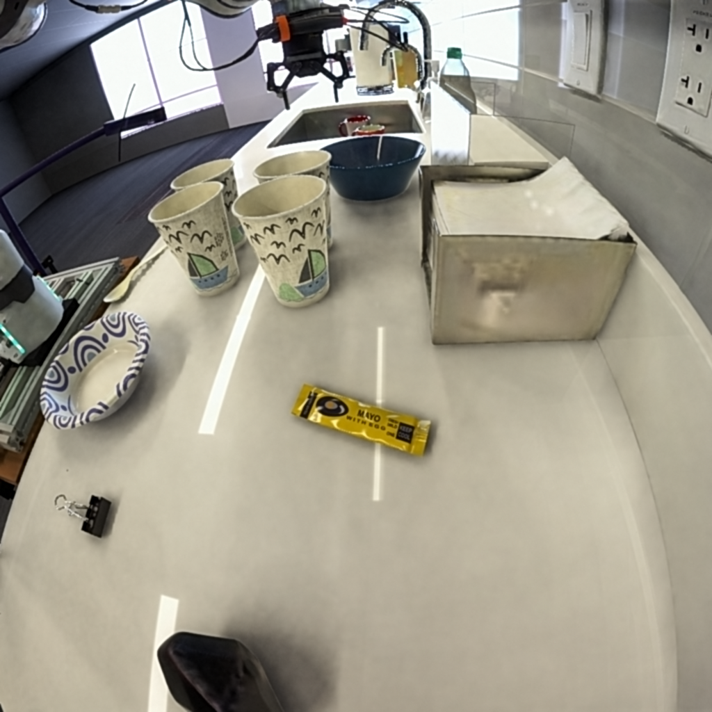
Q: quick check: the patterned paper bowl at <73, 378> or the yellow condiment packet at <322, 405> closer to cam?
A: yellow condiment packet
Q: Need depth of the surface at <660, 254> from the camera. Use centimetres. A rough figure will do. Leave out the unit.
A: 20
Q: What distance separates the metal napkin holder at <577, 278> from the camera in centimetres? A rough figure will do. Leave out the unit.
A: 24
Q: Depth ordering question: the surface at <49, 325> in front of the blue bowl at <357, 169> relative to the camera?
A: no
